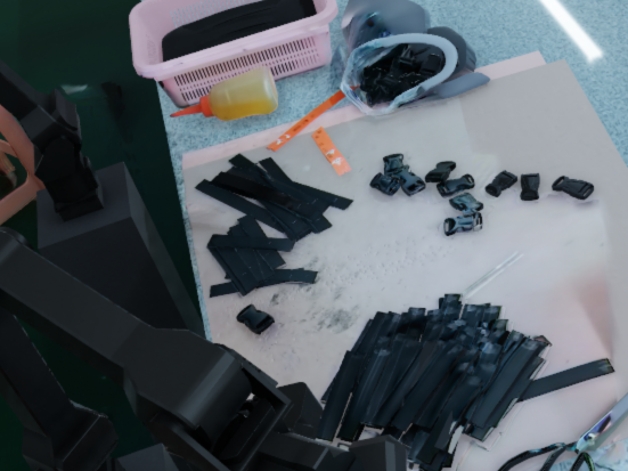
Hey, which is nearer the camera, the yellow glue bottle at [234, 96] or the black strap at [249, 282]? The black strap
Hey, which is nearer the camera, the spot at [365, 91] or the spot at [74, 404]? The spot at [74, 404]
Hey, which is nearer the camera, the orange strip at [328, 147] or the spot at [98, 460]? The spot at [98, 460]
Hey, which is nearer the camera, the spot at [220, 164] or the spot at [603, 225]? The spot at [603, 225]
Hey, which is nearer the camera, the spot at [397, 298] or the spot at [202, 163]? The spot at [397, 298]
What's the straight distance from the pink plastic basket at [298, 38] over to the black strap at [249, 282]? Around 1.5 feet
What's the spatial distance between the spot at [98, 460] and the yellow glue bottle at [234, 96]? Around 2.3 feet
